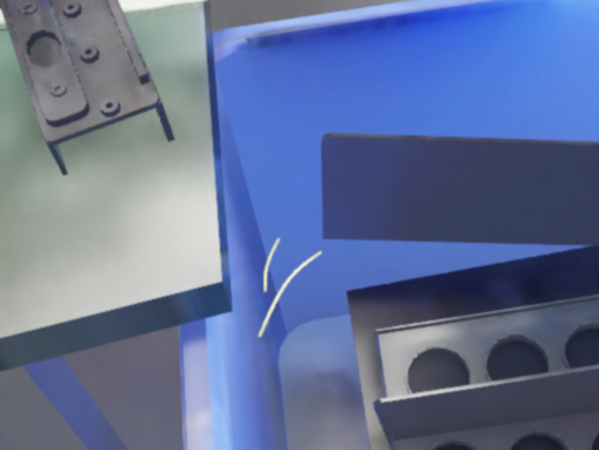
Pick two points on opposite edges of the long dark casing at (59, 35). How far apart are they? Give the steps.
True span ≈ 4.8 cm
Opposite edges: (15, 51), (123, 13)
Span in the image = √((123 − 15)² + (51 − 13)²) = 114 px
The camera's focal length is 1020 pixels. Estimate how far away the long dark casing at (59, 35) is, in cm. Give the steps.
Distance from the camera = focal length × true span / span in the image = 1020 × 4.8 / 114 = 42.9 cm
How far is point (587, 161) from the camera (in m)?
0.555
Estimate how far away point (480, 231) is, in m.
0.598
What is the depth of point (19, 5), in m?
0.444
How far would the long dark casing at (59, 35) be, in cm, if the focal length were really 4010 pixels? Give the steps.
Distance from the camera = focal length × true span / span in the image = 4010 × 4.8 / 114 = 168.8 cm
